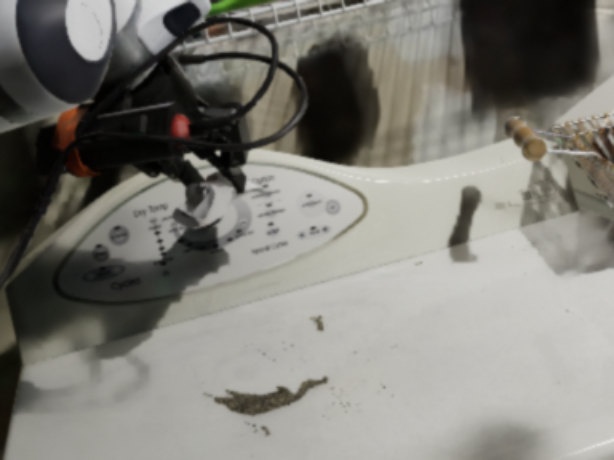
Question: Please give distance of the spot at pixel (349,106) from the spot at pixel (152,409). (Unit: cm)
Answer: 67.7 cm.

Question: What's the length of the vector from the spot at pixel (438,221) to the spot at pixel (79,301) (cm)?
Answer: 41.5 cm.

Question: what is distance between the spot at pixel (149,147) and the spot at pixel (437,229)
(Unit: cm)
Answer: 44.8 cm.

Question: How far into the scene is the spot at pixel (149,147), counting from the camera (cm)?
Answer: 63.2 cm.

